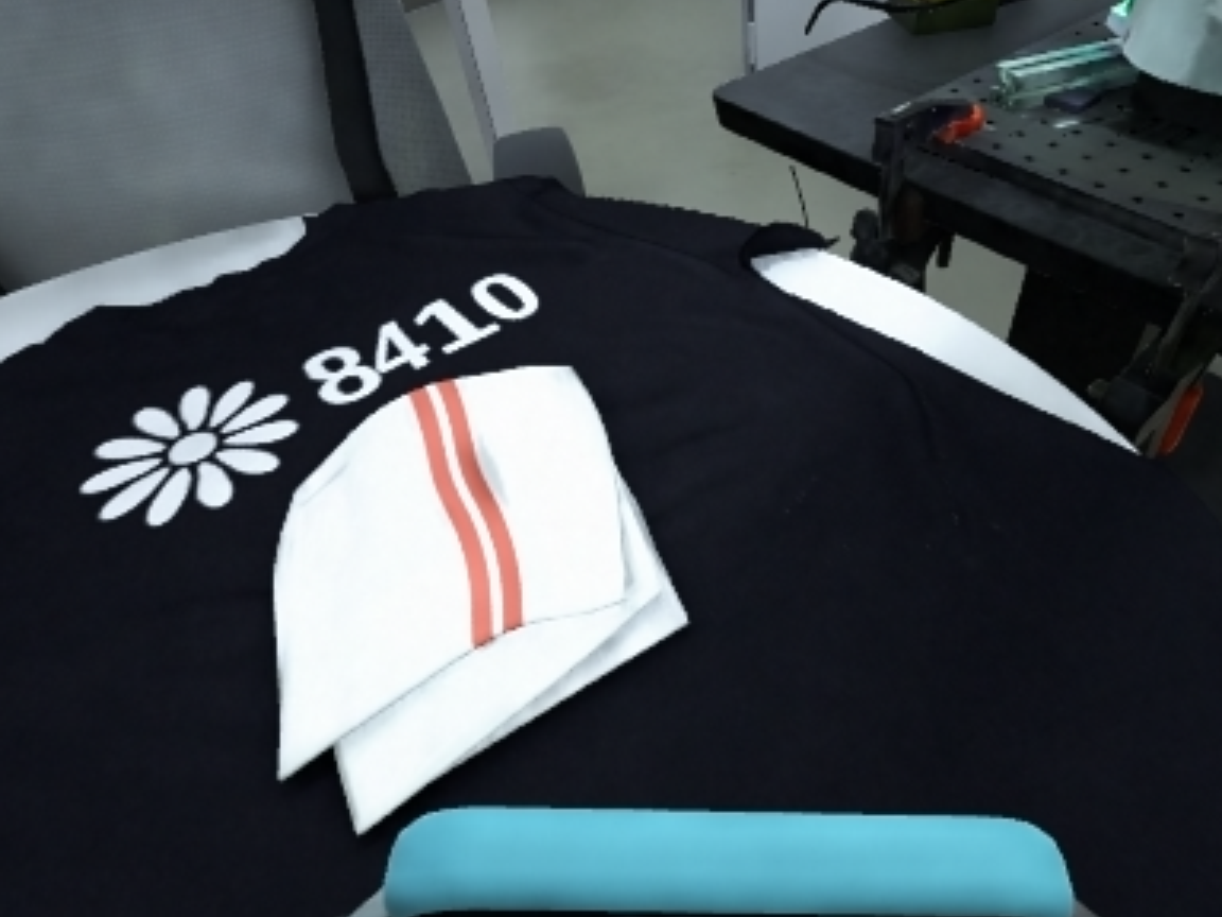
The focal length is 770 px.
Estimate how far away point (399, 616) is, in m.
0.317
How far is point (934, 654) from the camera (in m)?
0.316
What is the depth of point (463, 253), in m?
0.535
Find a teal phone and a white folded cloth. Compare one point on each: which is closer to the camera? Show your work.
Teal phone: pixel (641, 889), depth ≈ 7.0 cm
White folded cloth: pixel (504, 603), depth ≈ 32.7 cm
Compare the depths: 7.0 < 32.7
Closer to the camera: teal phone
